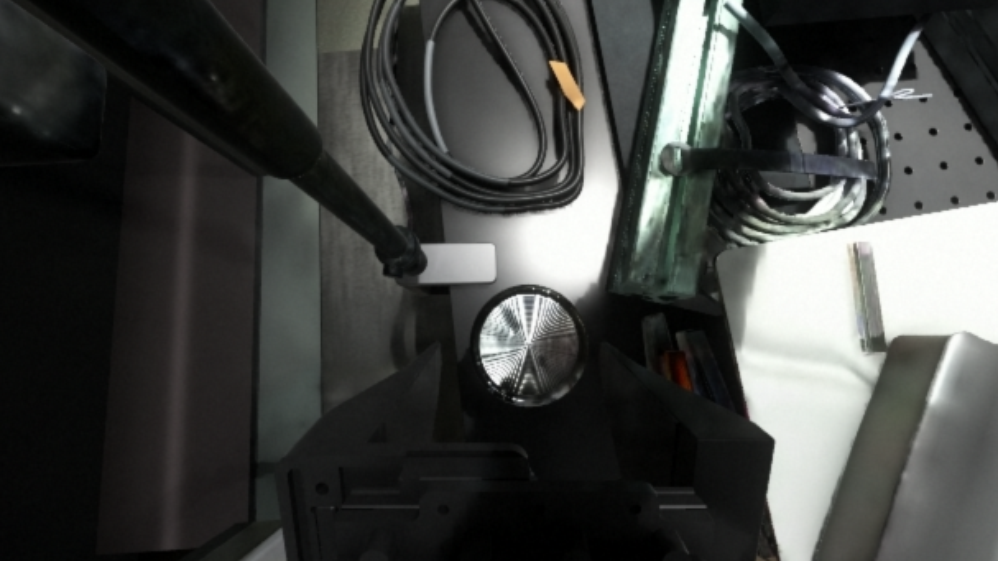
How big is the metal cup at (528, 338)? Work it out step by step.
Physical span ≈ 5.8 cm
Edge pixels: (528, 284), (528, 405)
Apparent span = 405 - 284 = 121 px
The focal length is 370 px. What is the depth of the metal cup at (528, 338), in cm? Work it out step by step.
Depth = focal length × physical span / apparent span = 370 × 5.8 / 121 = 17.7 cm
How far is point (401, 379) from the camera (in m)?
0.128
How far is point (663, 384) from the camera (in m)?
0.124
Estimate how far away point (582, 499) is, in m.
0.076
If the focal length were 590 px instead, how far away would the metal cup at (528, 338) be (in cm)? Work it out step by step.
Depth = focal length × physical span / apparent span = 590 × 5.8 / 121 = 28.3 cm
